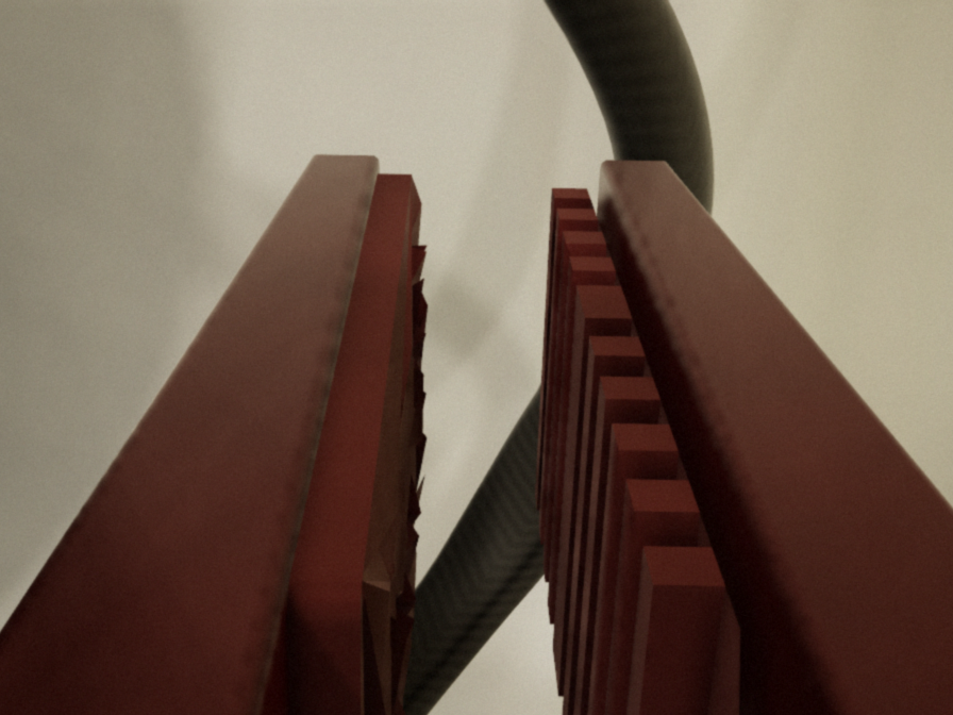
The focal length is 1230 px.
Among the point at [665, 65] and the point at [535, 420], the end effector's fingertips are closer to the point at [665, 65].
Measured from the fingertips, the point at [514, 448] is 0.08 meters away.
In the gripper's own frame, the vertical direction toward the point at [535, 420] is down.
